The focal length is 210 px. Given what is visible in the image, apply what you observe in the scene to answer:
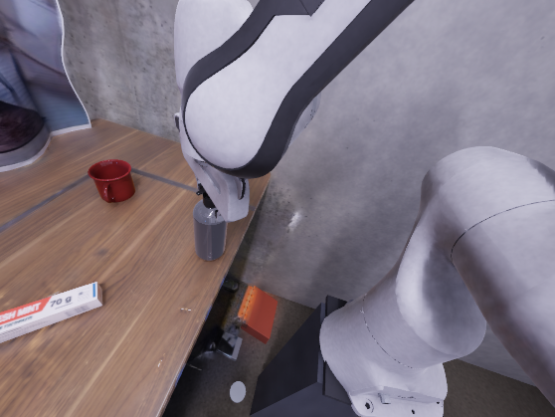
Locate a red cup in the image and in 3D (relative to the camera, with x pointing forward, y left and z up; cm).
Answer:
[110,180], at (48.5, 40.1, 7.0)

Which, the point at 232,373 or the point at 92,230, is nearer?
the point at 92,230

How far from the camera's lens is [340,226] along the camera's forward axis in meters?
0.916

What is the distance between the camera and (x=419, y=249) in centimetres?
26.0

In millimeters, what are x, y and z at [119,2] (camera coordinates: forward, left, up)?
(559, 455, 595)

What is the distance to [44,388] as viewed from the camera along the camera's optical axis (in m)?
0.294

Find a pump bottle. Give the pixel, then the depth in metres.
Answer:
[204, 238], 0.427 metres

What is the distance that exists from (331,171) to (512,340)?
0.647 meters

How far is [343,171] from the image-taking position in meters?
0.756

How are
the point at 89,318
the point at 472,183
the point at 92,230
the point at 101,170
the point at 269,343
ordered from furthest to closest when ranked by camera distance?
the point at 269,343, the point at 101,170, the point at 92,230, the point at 89,318, the point at 472,183

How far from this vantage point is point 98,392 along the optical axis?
0.305 m

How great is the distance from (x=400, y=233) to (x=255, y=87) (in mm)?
911

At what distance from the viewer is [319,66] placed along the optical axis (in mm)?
123

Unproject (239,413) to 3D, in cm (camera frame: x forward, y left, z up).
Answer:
(96.9, 17.5, -89.4)

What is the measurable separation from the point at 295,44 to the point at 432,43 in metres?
0.604

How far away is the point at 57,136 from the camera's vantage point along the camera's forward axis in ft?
2.193

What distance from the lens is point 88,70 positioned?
700 millimetres

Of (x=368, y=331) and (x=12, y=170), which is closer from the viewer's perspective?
(x=368, y=331)

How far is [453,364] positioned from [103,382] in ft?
5.826
